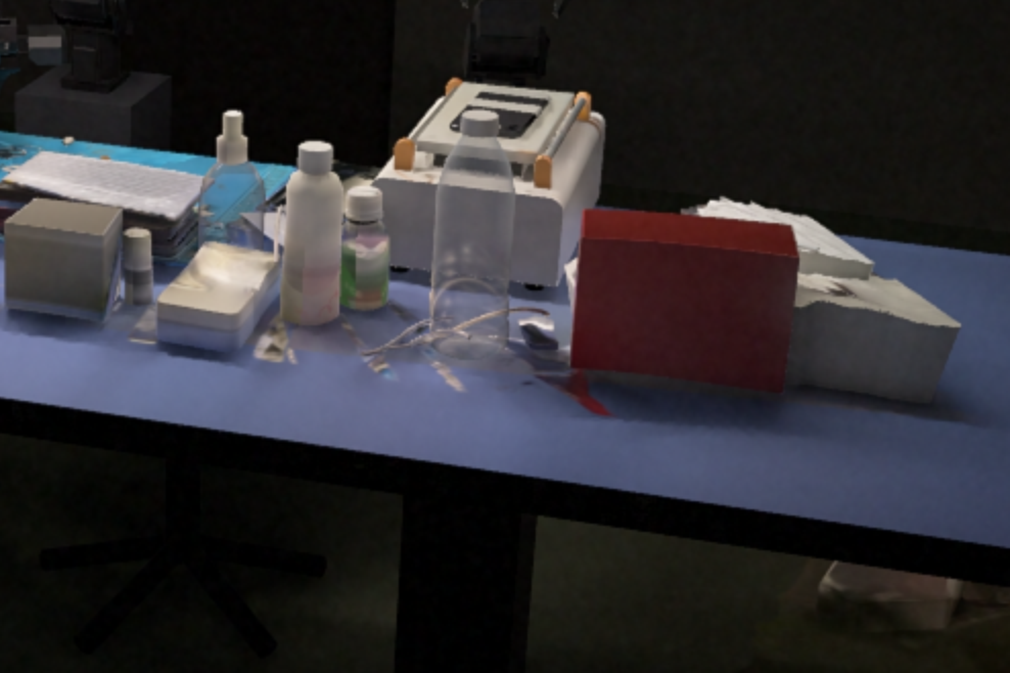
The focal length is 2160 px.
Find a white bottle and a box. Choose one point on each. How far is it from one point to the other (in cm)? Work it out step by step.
White bottle: at (301, 297), depth ~ 184.1 cm
Box: at (68, 258), depth ~ 181.9 cm
Offset in the image plane ~ 19.8 cm
Depth offset = 184.1 - 181.9 = 2.2 cm
Total distance = sqrt(offset in the image plane**2 + depth offset**2) = sqrt(19.8**2 + 2.2**2) = 19.9 cm
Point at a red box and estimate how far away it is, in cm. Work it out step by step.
Pixel: (651, 307)
Edge pixels: (574, 285), (792, 309)
Size in pixels = sqrt((792 - 574)**2 + (309 - 285)**2) = 219 px
Physical size ~ 17.4 cm
Depth = focal length * physical size / size in pixels = 2160 * 17.4 / 219 = 171.6 cm
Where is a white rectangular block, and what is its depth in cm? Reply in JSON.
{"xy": [215, 311], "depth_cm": 177.7}
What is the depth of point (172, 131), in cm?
293.7
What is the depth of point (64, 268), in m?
1.823
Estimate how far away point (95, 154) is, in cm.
226.0
